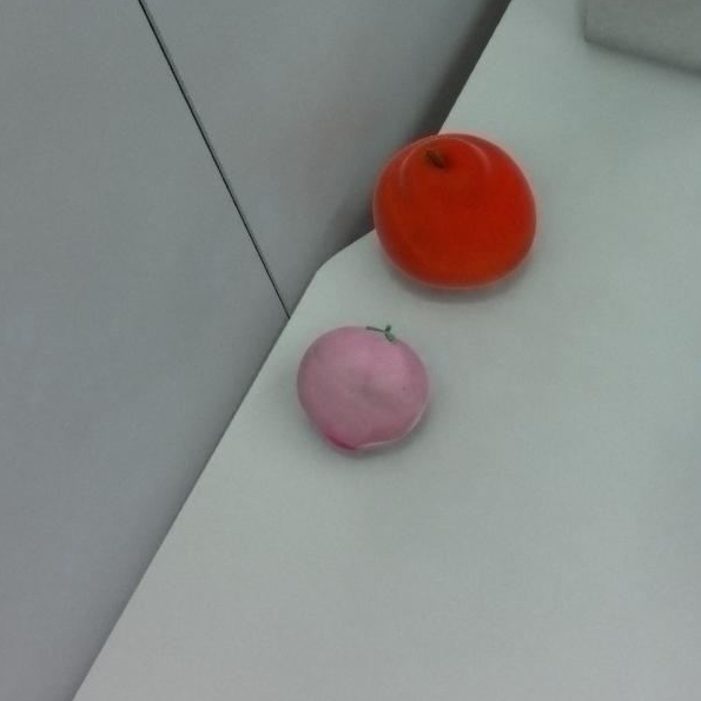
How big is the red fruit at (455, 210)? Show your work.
Real size ≈ 8.7 cm
Opposite edges: (372, 210), (535, 210)
Size in the image = 535 − 372 = 163 px
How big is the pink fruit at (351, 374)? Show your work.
Real size ≈ 6.5 cm
Opposite edges: (317, 338), (407, 433)
Size in the image = √((407 − 317)² + (433 − 338)²) = 131 px
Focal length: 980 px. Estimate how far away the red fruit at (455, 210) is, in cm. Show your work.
Depth = focal length × real size / size in the image = 980 × 8.7 / 163 = 52.3 cm
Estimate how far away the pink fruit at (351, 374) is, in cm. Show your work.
Depth = focal length × real size / size in the image = 980 × 6.5 / 131 = 48.6 cm
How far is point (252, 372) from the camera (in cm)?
55.8
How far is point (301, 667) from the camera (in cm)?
47.6
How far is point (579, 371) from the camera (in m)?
0.527
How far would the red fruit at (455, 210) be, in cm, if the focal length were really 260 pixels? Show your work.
Depth = focal length × real size / size in the image = 260 × 8.7 / 163 = 13.9 cm
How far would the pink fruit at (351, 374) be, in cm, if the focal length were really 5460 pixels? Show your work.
Depth = focal length × real size / size in the image = 5460 × 6.5 / 131 = 270.9 cm
